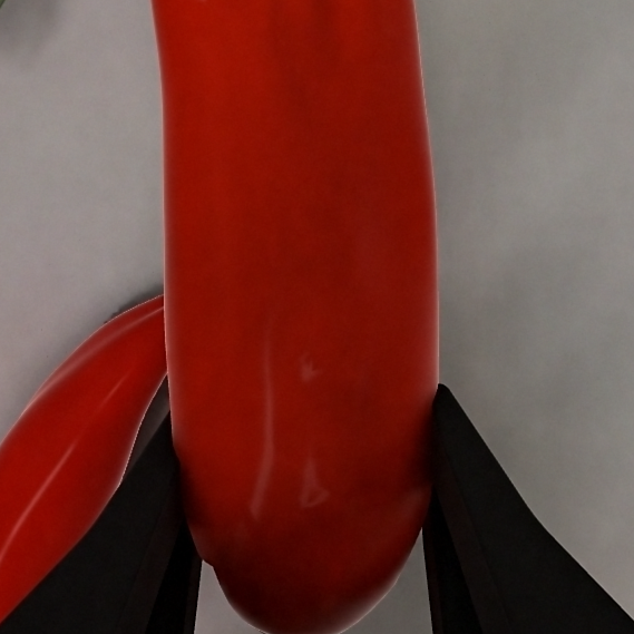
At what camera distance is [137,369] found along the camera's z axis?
160 millimetres

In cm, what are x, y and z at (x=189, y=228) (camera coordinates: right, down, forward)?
(-1.6, -1.1, 9.7)

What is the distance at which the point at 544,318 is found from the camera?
0.185m

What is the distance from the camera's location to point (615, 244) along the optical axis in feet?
0.599

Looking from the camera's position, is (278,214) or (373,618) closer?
(278,214)

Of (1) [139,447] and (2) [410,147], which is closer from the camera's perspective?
(2) [410,147]

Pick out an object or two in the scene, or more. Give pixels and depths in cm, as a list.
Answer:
- red pepper (290,416): 9.5 cm

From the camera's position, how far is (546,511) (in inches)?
7.56

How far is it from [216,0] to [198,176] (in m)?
0.022

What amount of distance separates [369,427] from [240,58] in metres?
0.049

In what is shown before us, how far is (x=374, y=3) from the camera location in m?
0.103

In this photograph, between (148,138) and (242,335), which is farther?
(148,138)

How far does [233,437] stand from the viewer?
0.312 feet

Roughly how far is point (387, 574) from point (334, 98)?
65 millimetres

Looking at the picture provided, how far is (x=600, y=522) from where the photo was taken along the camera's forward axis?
0.630 ft

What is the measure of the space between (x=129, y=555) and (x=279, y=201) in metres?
0.045

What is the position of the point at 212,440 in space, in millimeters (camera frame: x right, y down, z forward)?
(-13, 16, 96)

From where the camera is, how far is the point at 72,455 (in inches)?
6.15
